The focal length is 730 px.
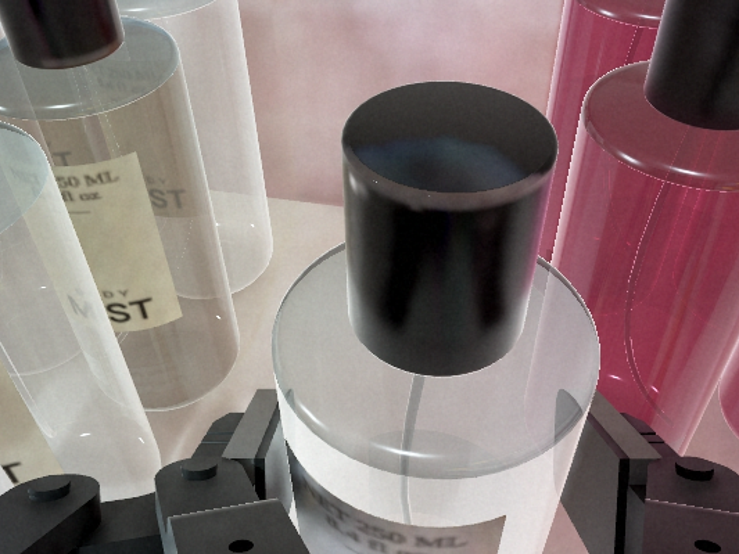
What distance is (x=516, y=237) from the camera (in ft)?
0.303

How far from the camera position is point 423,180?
87 millimetres

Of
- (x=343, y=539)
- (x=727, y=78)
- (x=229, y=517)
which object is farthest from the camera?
(x=727, y=78)

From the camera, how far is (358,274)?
0.337ft

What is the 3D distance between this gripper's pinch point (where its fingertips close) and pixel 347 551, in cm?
2.7

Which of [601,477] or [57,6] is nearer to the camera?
[601,477]

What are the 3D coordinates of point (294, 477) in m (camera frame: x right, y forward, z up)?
(-0.013, 0.127, -0.035)

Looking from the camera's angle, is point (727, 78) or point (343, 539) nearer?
point (343, 539)

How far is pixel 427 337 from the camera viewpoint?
0.102m

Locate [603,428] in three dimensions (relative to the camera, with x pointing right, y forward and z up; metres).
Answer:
(0.039, 0.120, -0.025)

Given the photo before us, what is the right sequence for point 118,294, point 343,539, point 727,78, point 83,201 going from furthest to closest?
point 118,294, point 83,201, point 727,78, point 343,539

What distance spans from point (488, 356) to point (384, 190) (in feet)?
0.109

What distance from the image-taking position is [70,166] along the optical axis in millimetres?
185

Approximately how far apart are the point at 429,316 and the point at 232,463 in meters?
0.035

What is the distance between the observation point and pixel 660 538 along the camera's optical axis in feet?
0.242

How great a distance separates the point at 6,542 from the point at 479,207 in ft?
0.217

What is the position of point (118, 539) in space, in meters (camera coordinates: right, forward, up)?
(-0.032, 0.094, -0.033)

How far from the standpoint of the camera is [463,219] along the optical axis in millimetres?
87

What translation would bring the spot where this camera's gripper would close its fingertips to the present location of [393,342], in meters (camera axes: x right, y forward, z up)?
(-0.008, -0.038, 0.023)

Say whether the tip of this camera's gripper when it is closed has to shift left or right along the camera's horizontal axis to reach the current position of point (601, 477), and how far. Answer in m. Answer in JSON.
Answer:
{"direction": "right", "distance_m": 0.026}

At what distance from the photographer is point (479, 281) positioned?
95 mm

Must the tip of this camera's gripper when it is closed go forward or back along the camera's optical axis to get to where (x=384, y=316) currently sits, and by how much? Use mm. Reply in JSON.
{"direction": "back", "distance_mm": 41}

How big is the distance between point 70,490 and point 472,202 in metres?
0.064

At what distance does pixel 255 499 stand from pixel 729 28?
123 millimetres

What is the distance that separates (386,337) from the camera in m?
0.105

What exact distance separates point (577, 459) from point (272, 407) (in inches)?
2.17

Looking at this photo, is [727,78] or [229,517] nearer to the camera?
[229,517]
